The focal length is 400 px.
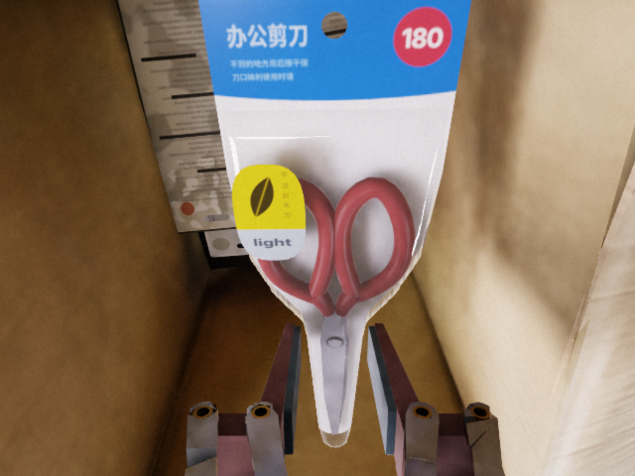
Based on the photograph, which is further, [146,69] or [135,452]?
[146,69]

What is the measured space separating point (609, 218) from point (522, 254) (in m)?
0.063

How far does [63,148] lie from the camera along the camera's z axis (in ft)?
0.776

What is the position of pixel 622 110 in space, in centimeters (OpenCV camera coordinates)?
(8.4, -3.5, 10.9)

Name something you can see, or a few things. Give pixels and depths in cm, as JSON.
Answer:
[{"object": "packaged scissors", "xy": [314, 163], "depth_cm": 13.8}]

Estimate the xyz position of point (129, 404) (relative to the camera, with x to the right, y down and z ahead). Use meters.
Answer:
(-0.129, 0.114, 0.274)

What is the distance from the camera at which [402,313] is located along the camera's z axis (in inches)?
15.61

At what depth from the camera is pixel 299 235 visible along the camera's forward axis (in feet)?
0.509

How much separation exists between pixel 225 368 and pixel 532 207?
294mm

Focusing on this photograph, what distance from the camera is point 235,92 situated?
13.6 cm

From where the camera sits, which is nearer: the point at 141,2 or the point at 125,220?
the point at 125,220

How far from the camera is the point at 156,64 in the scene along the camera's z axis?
1.103 ft

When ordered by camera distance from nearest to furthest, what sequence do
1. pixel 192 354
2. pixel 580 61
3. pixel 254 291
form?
pixel 580 61 → pixel 192 354 → pixel 254 291

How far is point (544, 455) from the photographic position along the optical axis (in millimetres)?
184

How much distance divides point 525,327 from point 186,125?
0.309 m

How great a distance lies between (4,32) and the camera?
0.659ft

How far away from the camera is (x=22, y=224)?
19.8 cm

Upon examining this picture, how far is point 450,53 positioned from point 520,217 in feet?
0.283
